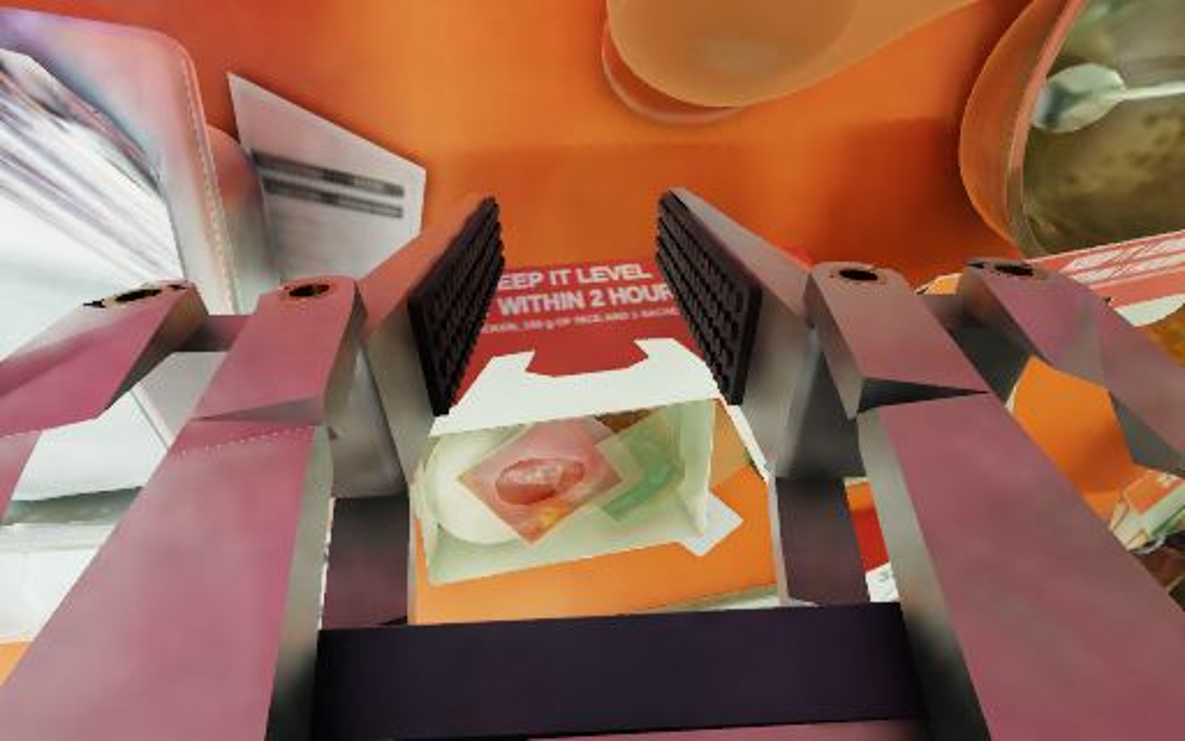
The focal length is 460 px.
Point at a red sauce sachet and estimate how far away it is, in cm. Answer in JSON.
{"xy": [561, 487], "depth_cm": 27.1}
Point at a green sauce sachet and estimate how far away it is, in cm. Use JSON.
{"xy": [683, 436], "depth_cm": 26.8}
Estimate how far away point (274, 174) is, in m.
0.216
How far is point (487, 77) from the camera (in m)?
0.221
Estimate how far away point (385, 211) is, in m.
0.232
